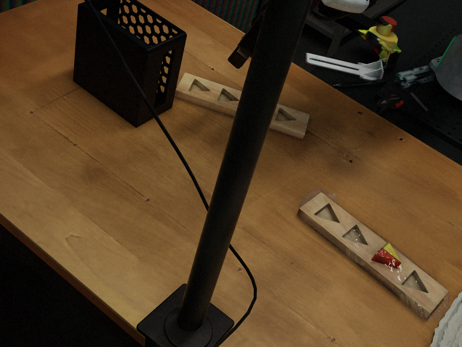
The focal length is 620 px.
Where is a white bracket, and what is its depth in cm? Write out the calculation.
Location: (376, 74)
Opposite edges: (305, 64), (383, 69)
Size in the image = √((383 − 305)² + (69 − 64)²) = 78 px
Actual size ≈ 16.5 cm
Distance from the camera = focal length × actual size / size in the image = 620 × 16.5 / 78 = 131.2 cm
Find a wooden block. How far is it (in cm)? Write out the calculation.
Location: (371, 243)
Opposite edges: (306, 195), (444, 314)
Size in the image = √((444 − 306)² + (314 − 195)²) = 182 px
Actual size ≈ 23.4 cm
Distance from the camera = focal length × actual size / size in the image = 620 × 23.4 / 182 = 79.7 cm
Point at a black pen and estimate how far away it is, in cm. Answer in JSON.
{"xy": [338, 85], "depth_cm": 126.8}
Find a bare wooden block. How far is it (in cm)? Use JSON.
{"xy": [223, 103], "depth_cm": 97.3}
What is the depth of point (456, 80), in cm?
126.0
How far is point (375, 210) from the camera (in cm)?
89.8
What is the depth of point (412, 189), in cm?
95.1
